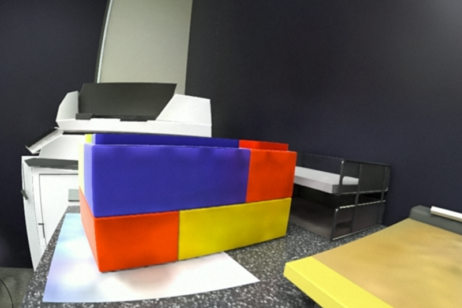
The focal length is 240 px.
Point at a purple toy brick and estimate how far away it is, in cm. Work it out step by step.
Position in the image: (146, 164)
Opposite edges: (167, 135), (167, 211)
Apparent size = 211 − 135 = 76 px
Real size ≈ 8.1 cm
Distance from the camera = focal length × real size ÷ apparent size = 240 × 8.1 ÷ 76 = 25.6 cm
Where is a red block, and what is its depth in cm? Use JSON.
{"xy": [106, 247], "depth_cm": 22.8}
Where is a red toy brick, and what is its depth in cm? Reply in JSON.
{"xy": [272, 158], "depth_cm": 32.2}
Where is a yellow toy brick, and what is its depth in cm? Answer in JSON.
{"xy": [229, 229], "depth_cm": 30.7}
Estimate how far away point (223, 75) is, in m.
1.13
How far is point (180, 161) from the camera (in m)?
0.25
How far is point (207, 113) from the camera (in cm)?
88.5
